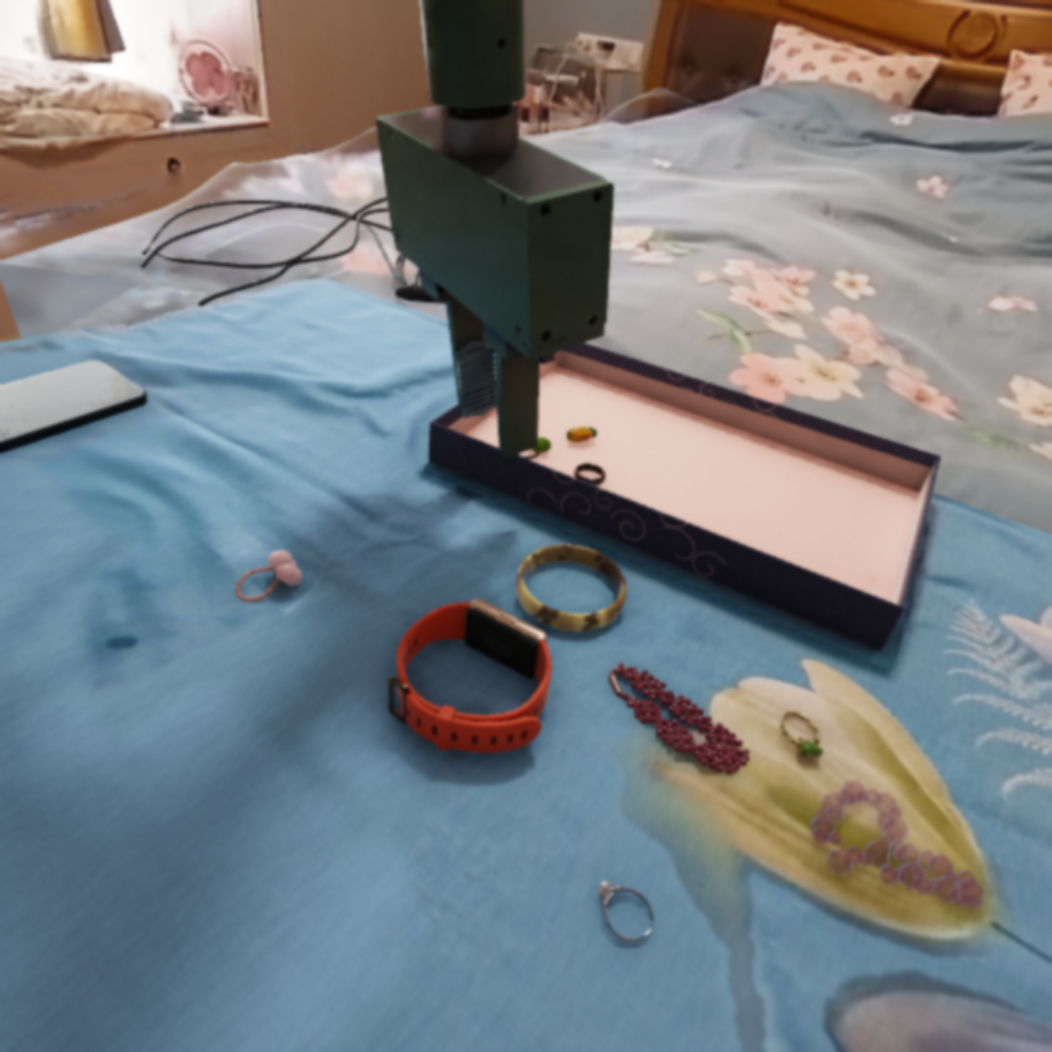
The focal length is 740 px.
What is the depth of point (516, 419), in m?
0.423
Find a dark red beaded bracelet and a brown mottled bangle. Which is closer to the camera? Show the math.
Dark red beaded bracelet: at (682, 737), depth ≈ 34.0 cm
Brown mottled bangle: at (554, 615), depth ≈ 38.9 cm
Depths: 34.0 < 38.9
Closer to the camera: dark red beaded bracelet
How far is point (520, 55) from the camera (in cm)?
31.6
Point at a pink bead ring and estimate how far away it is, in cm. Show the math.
Position in the image: (276, 561)
Edge pixels: (235, 589), (295, 564)
Apparent size = √((295 − 235)² + (589 − 564)²) = 65 px
Physical size ≈ 3.4 cm
Depth = focal length × physical size / apparent size = 740 × 3.4 / 65 = 38.7 cm
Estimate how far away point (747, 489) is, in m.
0.517
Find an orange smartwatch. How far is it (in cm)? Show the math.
Position in the image: (531, 661)
Edge pixels: (398, 651), (544, 705)
Apparent size = √((544 − 398)² + (705 − 651)²) = 156 px
Physical size ≈ 7.1 cm
Depth = focal length × physical size / apparent size = 740 × 7.1 / 156 = 33.7 cm
